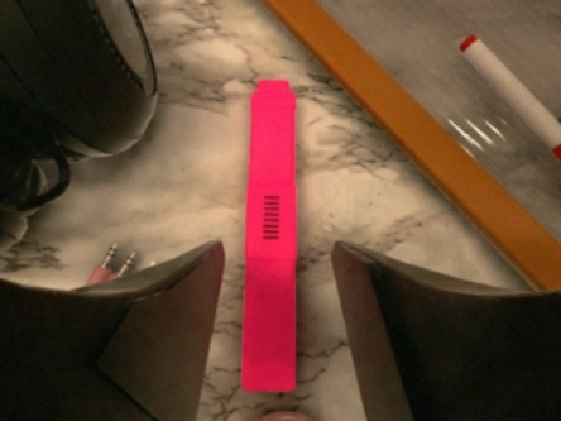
What distance is the black headphone cable located at <58, 159> from the camera at? Round it.
Answer:
0.10 m
What's the z-distance of the marker located at <511, 86> from the camera? Round it.
Answer:
0.15 m
Distance from camera to the point at <301, 302>: does it exceed 0.073 m? Yes or no?
Answer:
yes
If I'm looking through this camera, how far away is the point at <316, 84>? Round it.
Answer:
0.18 m
What's the distance from my viewpoint to the point at <252, 364>? Round it.
Answer:
0.14 m
What's the camera's distance to the point at <164, 312>? Round it.
Answer:
0.06 m
Depth to the point at <350, 164>, please. Round it.
Answer:
0.17 m
